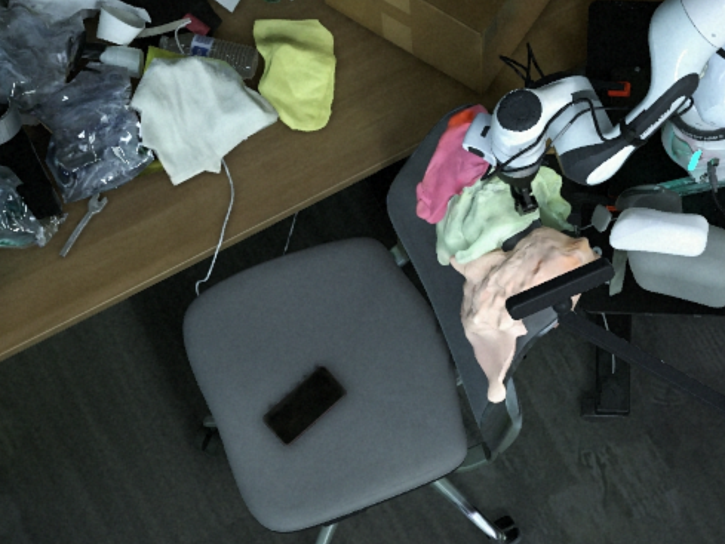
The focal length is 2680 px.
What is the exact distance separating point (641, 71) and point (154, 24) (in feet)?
2.995

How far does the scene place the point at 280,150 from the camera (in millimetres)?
4936

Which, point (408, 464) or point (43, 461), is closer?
point (408, 464)

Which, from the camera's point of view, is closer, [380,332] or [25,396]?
[380,332]

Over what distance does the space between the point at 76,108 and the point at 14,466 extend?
0.949 metres

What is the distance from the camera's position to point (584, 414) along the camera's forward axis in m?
5.391

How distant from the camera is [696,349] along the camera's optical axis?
5.497m

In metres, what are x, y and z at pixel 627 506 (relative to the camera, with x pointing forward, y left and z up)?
(5.391, -0.533, -0.471)

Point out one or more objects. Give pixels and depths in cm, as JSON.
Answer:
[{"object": "clear plastic bag", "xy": [94, 104], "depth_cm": 485.3}, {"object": "white cloth", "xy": [178, 103], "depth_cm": 489.4}, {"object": "grey chair", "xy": [255, 332], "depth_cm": 497.2}]

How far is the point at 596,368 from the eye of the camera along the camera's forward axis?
17.708 feet

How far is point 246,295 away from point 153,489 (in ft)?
2.120

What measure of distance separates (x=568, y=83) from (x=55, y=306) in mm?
1152

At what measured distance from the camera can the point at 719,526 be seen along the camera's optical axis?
5.367 metres

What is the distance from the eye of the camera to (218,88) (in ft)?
16.089

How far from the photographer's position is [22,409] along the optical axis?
5.522 meters

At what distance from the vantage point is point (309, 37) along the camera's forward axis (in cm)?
500.2

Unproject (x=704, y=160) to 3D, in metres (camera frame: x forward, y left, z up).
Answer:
(4.693, -0.599, 0.195)
